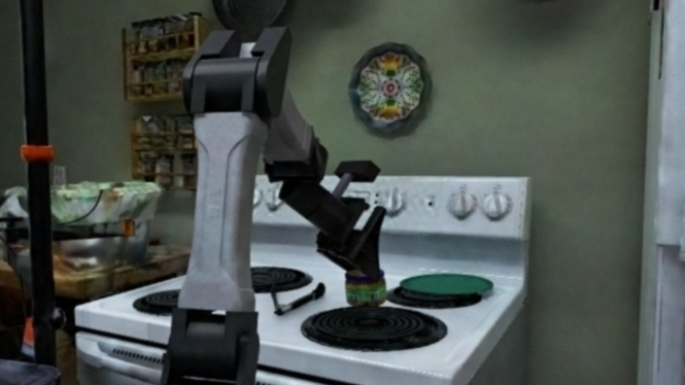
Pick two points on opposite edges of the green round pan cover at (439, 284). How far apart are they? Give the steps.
Real span ~ 19.2 cm
Edges: (399, 284), (493, 284)
Span in pixels = 493 - 399 = 94 px
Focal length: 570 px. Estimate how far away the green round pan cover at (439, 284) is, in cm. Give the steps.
Distance from the camera = focal length * real span / span in pixels = 570 * 19.2 / 94 = 116.4 cm
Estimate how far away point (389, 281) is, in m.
1.335
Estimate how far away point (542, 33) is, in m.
1.284
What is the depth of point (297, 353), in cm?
87.7
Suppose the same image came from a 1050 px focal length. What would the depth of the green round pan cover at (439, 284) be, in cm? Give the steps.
Distance from the camera = focal length * real span / span in pixels = 1050 * 19.2 / 94 = 214.5 cm
